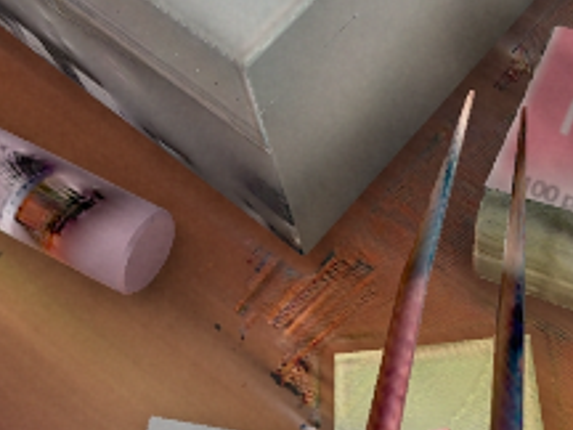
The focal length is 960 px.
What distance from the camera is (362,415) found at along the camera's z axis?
0.28 m

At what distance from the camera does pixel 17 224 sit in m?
0.30

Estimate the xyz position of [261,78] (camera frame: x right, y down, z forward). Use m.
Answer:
(-0.005, -0.030, 0.213)

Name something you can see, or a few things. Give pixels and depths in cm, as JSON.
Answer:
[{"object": "white box", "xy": [423, 43], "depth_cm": 27.5}]

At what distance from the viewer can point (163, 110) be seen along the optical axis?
28.4cm

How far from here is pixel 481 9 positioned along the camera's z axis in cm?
29.6

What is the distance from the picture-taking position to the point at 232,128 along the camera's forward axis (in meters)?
0.25

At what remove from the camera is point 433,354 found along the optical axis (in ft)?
0.94

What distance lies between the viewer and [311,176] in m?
0.27

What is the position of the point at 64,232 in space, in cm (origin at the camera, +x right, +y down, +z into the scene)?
(-6.3, 0.5, 29.2)

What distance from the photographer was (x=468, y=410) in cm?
27.8
